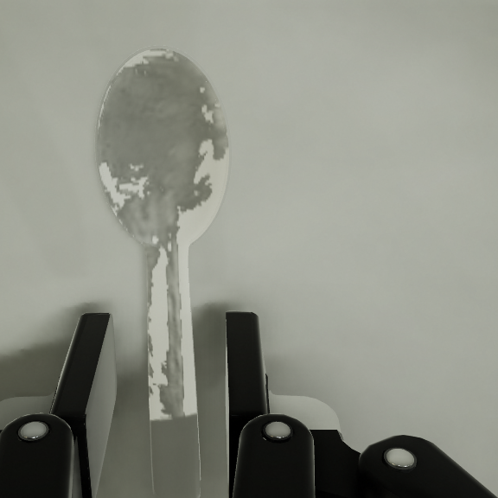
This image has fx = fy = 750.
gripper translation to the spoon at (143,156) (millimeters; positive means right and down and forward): -6, -41, 11
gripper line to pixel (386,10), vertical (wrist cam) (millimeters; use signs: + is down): -70
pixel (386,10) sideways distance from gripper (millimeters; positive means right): 43
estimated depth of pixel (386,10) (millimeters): 145
